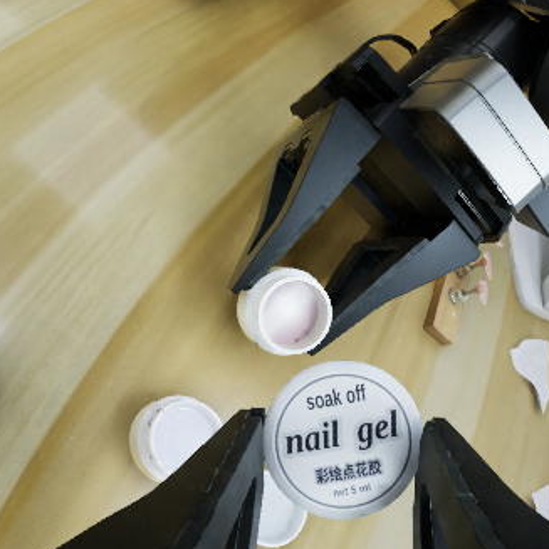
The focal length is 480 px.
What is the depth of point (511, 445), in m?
0.321
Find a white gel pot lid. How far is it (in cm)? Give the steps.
Location: (323, 418)
Endpoints: (343, 359), (343, 518)
Apparent span = 518 − 359 = 159 px
Actual span ≈ 3.3 cm
Depth = focal length × actual span ÷ apparent span = 480 × 3.3 ÷ 159 = 10.0 cm
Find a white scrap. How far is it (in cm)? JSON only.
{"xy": [533, 355], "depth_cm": 36.1}
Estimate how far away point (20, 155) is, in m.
0.161
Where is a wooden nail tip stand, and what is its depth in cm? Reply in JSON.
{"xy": [440, 328], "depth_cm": 28.5}
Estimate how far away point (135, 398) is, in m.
0.174
